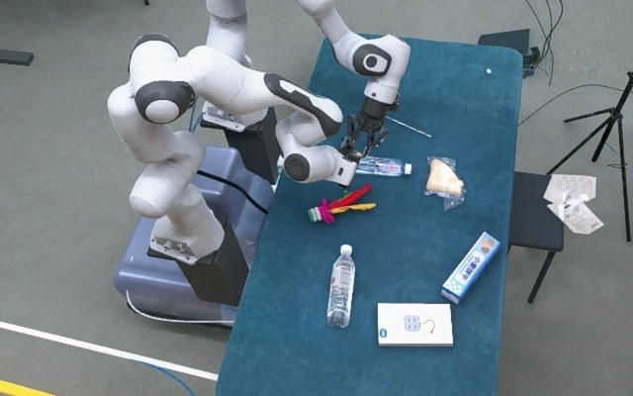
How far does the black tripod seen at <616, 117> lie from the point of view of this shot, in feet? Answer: ~7.9 ft
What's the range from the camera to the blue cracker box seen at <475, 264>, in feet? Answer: ~5.6 ft
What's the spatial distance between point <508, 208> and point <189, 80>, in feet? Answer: ~3.4 ft
